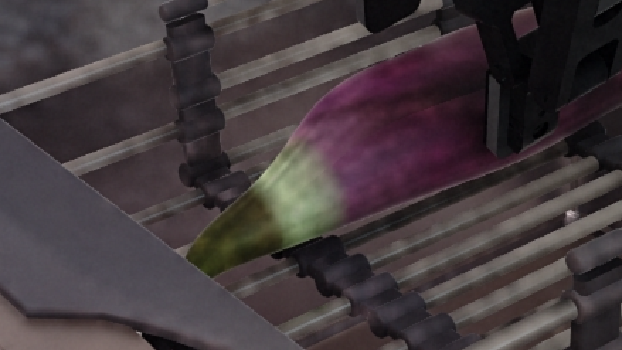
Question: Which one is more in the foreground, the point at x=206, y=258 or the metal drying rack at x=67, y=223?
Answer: the metal drying rack at x=67, y=223

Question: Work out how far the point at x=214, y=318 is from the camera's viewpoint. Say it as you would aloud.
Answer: thirty-six centimetres

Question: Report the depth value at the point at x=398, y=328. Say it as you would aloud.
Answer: forty-seven centimetres

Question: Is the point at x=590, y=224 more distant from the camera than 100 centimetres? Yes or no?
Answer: no

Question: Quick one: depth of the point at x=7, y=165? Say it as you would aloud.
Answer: forty-two centimetres

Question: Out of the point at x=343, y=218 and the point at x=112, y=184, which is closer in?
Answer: the point at x=343, y=218

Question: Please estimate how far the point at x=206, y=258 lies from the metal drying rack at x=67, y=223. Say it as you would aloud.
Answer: nine centimetres

